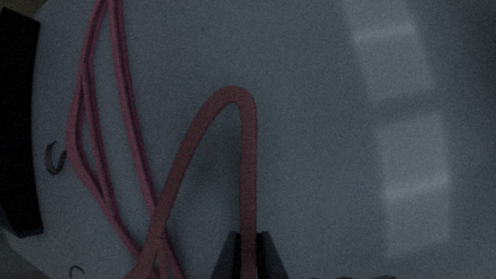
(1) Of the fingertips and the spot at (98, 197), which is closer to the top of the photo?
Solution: The spot at (98, 197) is nearer the top of the photo than the fingertips.
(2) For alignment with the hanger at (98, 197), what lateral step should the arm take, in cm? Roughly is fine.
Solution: 18 cm left or so.
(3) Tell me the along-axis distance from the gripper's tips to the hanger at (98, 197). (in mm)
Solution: The hanger at (98, 197) is 107 mm ahead.
